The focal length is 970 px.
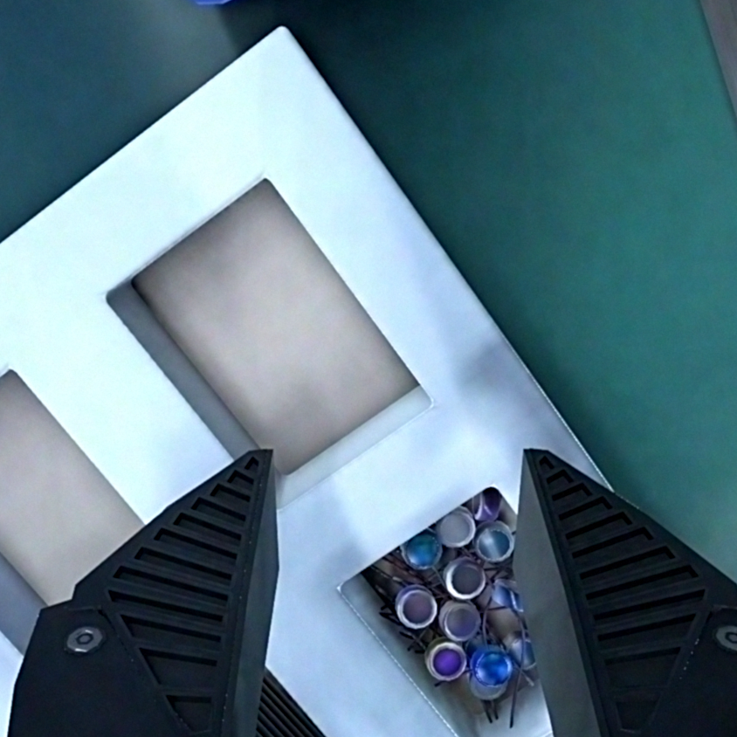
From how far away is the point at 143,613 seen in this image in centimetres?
13.7

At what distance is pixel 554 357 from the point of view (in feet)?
0.753

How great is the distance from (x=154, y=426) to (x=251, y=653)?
7.3 cm

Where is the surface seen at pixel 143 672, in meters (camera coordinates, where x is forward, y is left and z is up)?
(0.127, 0.029, -0.040)

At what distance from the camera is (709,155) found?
0.219 m

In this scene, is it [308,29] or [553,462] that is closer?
[553,462]

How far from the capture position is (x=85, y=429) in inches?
8.09

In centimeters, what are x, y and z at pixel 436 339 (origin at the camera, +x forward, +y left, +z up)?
(20.2, -1.4, 0.6)

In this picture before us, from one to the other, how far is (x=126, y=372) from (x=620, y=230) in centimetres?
11.4

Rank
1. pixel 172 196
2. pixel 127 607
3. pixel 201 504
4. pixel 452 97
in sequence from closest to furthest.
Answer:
pixel 127 607 → pixel 201 504 → pixel 172 196 → pixel 452 97

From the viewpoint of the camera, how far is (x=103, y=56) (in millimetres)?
211

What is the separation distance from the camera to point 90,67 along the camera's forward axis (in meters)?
0.212

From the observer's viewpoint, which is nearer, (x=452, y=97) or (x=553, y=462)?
(x=553, y=462)

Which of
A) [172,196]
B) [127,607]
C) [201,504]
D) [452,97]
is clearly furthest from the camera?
[452,97]

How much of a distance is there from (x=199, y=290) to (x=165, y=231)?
27mm

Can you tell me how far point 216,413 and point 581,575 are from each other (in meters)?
0.100

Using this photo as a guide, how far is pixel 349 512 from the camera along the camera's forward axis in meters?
0.211

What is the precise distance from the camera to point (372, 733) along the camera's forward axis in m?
0.224

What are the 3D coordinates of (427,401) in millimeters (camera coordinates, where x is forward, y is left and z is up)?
(211, -13, -7)

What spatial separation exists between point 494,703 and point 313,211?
0.444ft

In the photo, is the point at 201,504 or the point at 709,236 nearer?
the point at 201,504

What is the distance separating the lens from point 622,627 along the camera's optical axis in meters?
0.135

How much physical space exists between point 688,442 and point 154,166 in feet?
0.457
